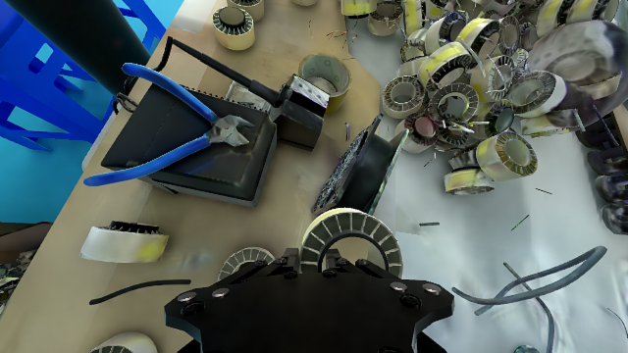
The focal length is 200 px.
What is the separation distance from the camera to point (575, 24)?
0.345 metres

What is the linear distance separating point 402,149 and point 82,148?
139.0 centimetres

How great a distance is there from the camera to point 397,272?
12.8 cm

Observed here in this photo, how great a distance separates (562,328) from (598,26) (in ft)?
1.627

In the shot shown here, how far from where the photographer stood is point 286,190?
300mm

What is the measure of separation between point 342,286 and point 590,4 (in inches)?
24.21

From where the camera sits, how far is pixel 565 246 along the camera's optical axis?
0.368 metres

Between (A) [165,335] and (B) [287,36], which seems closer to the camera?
(A) [165,335]

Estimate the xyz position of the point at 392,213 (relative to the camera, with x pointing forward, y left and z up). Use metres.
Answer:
(0.324, -0.128, -0.060)

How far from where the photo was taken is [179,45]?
214 millimetres

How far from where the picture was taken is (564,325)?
323 millimetres

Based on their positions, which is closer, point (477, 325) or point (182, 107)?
point (182, 107)

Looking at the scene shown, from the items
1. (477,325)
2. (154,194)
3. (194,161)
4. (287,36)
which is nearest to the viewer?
(194,161)

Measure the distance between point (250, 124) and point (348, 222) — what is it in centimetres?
15.9

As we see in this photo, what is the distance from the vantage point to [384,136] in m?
0.364

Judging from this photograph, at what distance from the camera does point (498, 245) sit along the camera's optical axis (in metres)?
0.343

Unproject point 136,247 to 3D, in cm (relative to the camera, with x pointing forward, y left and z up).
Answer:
(19.7, 17.7, -7.1)
